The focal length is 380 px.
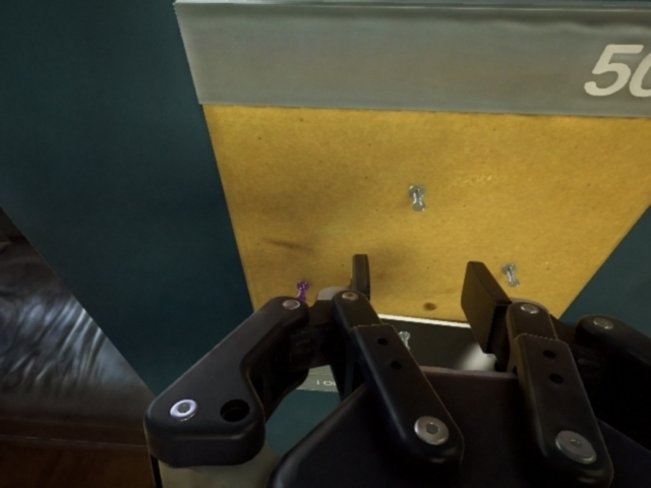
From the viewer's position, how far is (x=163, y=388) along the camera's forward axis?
460mm

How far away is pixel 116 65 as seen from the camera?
7.16 inches

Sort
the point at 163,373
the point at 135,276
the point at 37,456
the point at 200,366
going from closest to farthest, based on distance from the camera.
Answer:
1. the point at 200,366
2. the point at 135,276
3. the point at 163,373
4. the point at 37,456

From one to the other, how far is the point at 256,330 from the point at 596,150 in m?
0.18

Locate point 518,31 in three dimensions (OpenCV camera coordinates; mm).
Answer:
(73, -80, 144)

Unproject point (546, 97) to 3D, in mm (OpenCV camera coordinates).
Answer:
(93, -62, 161)

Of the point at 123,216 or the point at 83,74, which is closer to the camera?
the point at 83,74

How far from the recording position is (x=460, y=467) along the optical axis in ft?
0.23

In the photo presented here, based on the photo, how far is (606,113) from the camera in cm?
16.4

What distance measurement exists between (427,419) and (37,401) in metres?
1.41

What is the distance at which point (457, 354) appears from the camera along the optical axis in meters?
0.32

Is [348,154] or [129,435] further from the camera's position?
[129,435]

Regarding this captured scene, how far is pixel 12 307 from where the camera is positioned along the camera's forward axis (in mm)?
1312

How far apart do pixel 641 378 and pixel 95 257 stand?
318mm

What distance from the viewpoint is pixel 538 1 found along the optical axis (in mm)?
144

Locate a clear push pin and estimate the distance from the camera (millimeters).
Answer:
[418, 190], 200 millimeters

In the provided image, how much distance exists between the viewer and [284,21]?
0.15 metres

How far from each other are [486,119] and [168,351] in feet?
1.18
